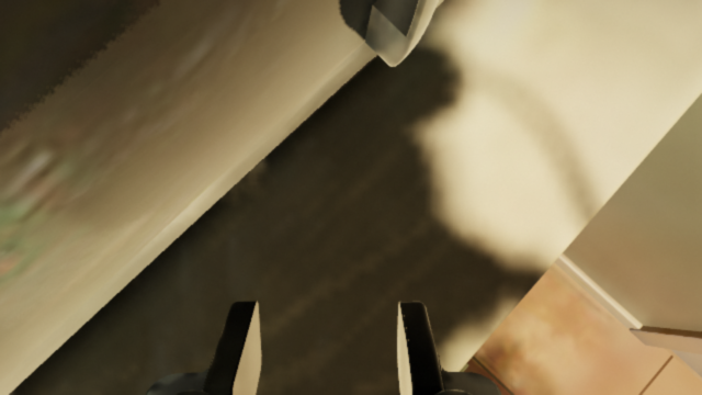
Point (684, 279) from point (267, 116), distance? Measure in inches. No need to be exact. Number only.
Answer:
33
Point (105, 330) from point (122, 269), distance? Measure in inches. No need to be exact. Number only.
Answer:
3
Point (303, 279) from point (184, 81), distance? Measure in inches. No need to be exact. Number only.
Answer:
7
Depth comparison between point (246, 291) and point (684, 279): which is farther?
Answer:
point (684, 279)
Please tell me the depth of point (184, 81) as seen from the camera. Measure in inches. No need to be exact. Number only.
Answer:
7
what is distance of point (267, 116) to the camera
Measure in inches. No need to be exact. Number only.
Answer:
11
